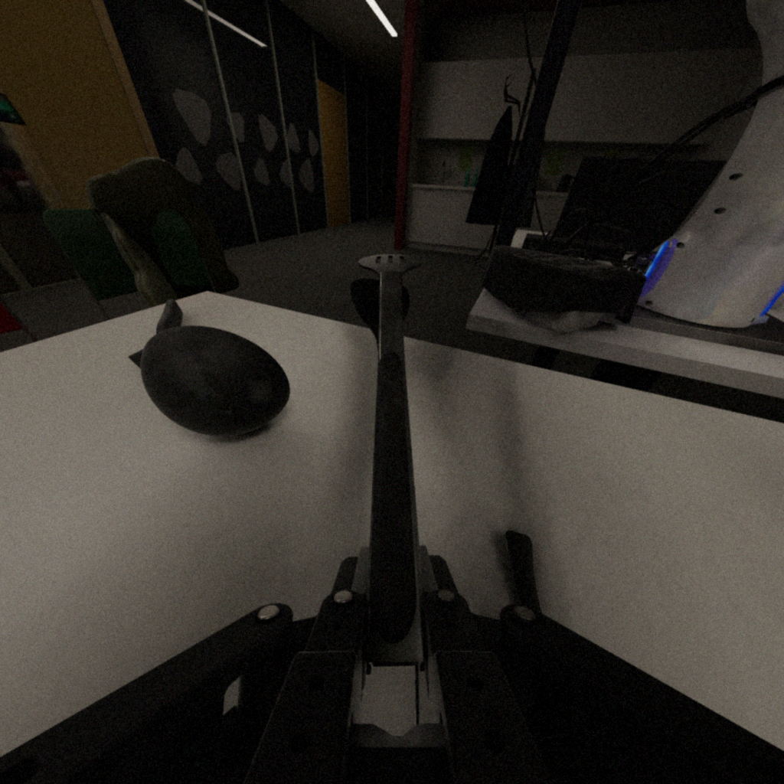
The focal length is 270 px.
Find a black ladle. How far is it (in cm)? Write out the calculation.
Location: (219, 402)
Edge pixels: (178, 424), (237, 335)
Size in pixels = √((237 − 178)² + (424 − 335)²) = 107 px
Actual size ≈ 6.8 cm
Distance from the camera = focal length × actual size / size in pixels = 270 × 6.8 / 107 = 17.2 cm
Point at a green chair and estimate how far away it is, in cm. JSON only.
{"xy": [114, 282], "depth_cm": 95.8}
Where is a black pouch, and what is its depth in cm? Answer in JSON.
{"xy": [543, 285], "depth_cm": 34.8}
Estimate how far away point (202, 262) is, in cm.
107.7
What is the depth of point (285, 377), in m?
0.196
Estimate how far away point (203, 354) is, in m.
0.158
